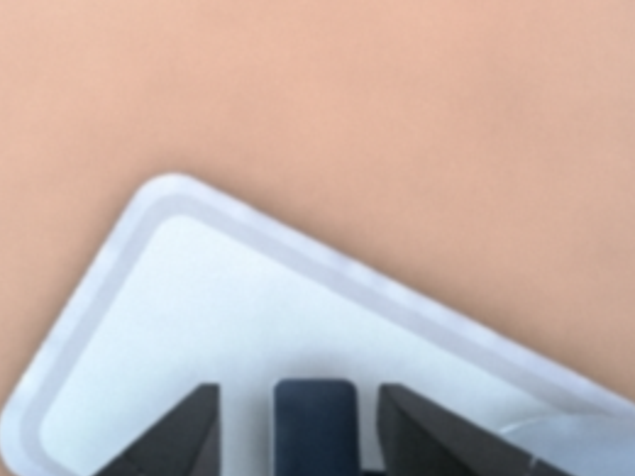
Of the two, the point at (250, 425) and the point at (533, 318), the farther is the point at (533, 318).
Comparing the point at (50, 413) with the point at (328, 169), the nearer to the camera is the point at (50, 413).
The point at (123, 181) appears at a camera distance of 14.7 cm.
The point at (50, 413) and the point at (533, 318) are 12.1 cm apart.
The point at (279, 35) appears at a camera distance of 16.4 cm.
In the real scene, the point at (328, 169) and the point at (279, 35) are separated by 4.3 cm, point to point.
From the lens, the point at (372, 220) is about 15.3 cm away.
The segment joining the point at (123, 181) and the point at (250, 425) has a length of 7.3 cm.
